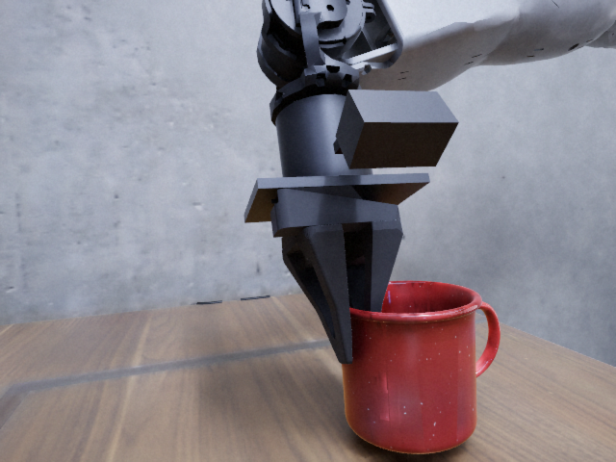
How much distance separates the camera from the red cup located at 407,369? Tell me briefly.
22.4 centimeters or so.
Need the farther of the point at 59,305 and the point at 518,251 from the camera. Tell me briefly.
The point at 518,251, it's more distant.
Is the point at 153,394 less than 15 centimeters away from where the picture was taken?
No
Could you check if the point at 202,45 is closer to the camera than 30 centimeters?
No
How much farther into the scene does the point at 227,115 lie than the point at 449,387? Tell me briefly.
Roughly 39.5 centimeters.
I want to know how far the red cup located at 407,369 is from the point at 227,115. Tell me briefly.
Estimated: 49.8 centimeters.
